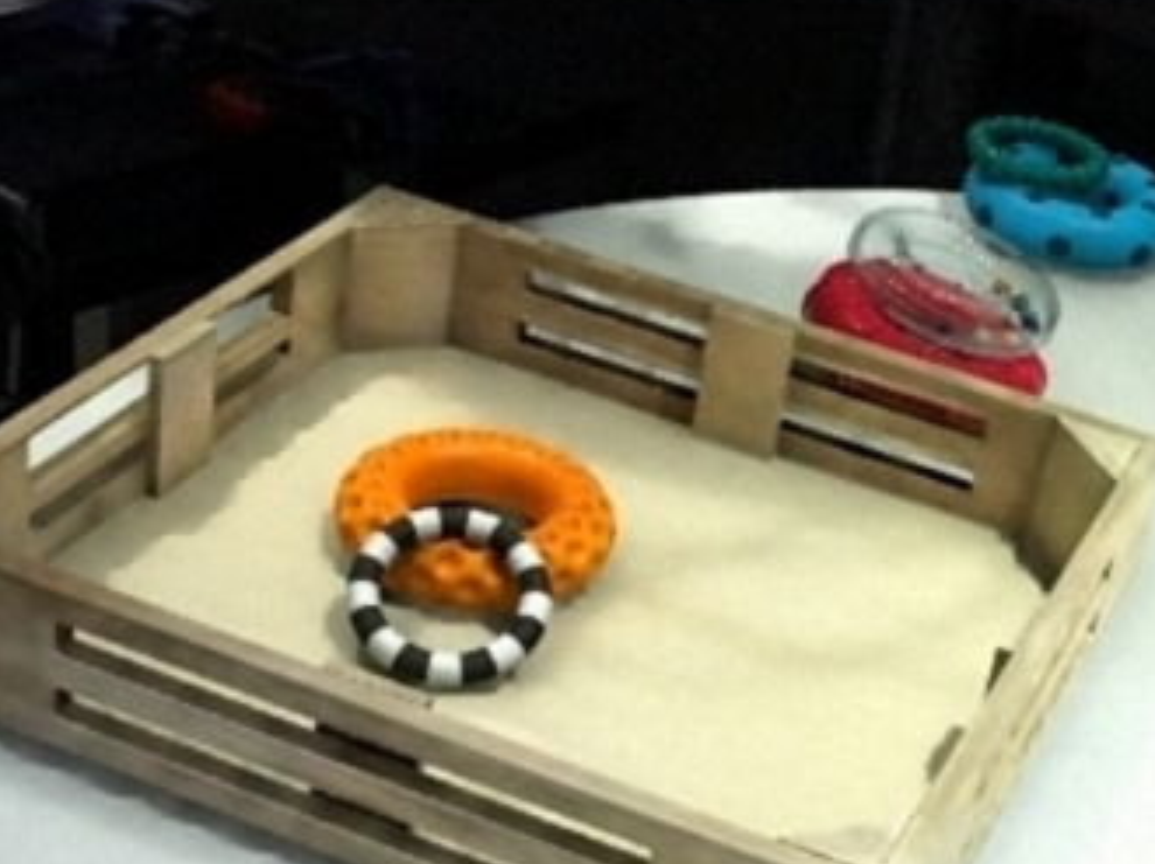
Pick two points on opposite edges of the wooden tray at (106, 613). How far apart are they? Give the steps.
True size ≈ 30.8 cm
Opposite edges: (73, 379), (1029, 758)
Size in the image = √((1029 - 73)² + (758 - 379)²) = 1028 px
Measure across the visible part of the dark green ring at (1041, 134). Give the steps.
True size ≈ 6.3 cm
Opposite edges: (966, 141), (1108, 169)
Size in the image = √((1108 - 966)² + (169 - 141)²) = 145 px
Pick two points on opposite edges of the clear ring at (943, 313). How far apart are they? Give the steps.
True size ≈ 8.2 cm
Opposite edges: (854, 232), (1052, 331)
Size in the image = √((1052 - 854)² + (331 - 232)²) = 221 px
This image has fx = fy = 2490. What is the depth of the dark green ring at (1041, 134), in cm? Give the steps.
Distance = focal length × true size / size in the image = 2490 × 6.3 / 145 = 108.2 cm
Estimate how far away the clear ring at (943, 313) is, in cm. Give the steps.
Distance = focal length × true size / size in the image = 2490 × 8.2 / 221 = 92.4 cm
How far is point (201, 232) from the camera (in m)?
1.022
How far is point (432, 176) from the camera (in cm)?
112.4
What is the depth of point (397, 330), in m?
0.898
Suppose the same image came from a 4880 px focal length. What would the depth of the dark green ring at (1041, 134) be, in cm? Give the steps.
Distance = focal length × true size / size in the image = 4880 × 6.3 / 145 = 212.0 cm
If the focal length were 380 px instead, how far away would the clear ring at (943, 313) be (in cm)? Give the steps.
Distance = focal length × true size / size in the image = 380 × 8.2 / 221 = 14.1 cm
